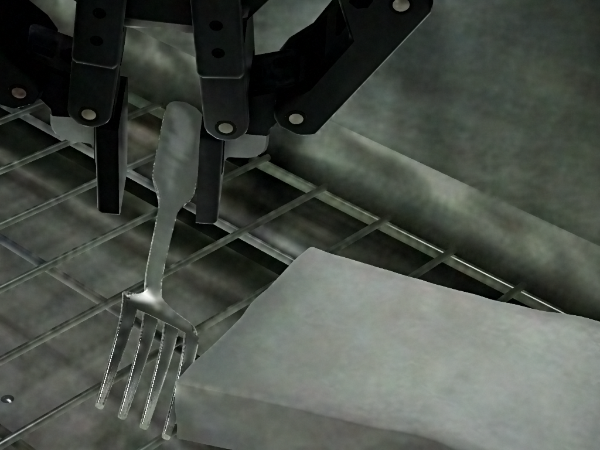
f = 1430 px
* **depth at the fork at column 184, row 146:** 497 mm
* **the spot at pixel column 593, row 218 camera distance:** 454 mm
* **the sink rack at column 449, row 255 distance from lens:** 465 mm
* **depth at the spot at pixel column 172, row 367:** 451 mm
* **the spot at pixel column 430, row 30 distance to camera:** 470 mm
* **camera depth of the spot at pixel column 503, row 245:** 478 mm
